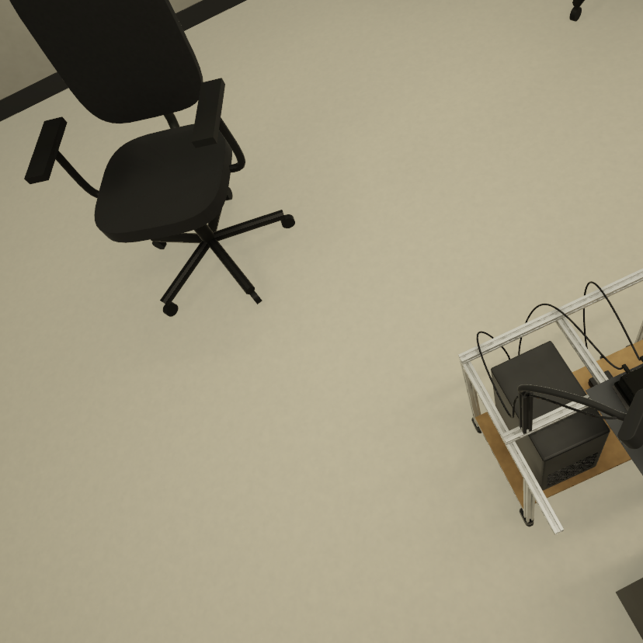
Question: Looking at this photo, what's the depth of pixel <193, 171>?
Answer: ~2.00 metres.

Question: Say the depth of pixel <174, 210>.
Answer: ~1.93 metres.

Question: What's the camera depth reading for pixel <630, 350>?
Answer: ~1.55 metres.

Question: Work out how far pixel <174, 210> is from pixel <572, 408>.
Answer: ~1.46 metres.

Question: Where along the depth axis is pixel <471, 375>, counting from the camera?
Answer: ~1.29 metres.

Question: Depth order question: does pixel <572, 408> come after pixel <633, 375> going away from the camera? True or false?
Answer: False.

